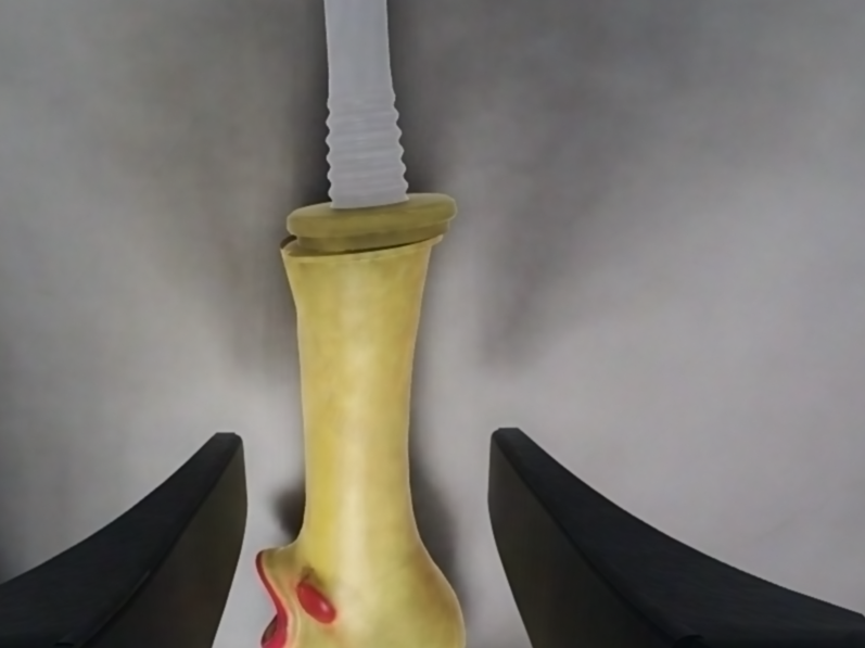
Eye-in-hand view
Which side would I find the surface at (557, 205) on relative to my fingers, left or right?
Right.
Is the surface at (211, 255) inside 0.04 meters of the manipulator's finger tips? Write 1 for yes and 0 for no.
0
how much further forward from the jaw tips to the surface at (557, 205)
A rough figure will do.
About 0.03 meters.
